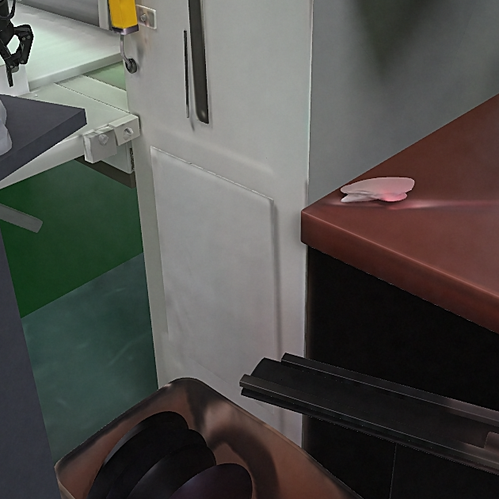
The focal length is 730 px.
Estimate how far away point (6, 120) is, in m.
0.50
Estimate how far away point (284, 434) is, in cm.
125.4
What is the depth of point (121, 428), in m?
1.27
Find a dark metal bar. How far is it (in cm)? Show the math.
Position in the image: (305, 379)
Opposite edges: (385, 439), (402, 385)
Span in the image = √((402 − 385)² + (439 − 385)²) = 57 px
True span ≈ 5.7 cm
Depth = focal length × true span / span in the image = 730 × 5.7 / 57 = 73.0 cm
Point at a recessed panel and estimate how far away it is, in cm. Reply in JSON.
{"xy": [196, 258], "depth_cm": 123.7}
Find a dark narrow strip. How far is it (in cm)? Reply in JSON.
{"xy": [199, 89], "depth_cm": 105.8}
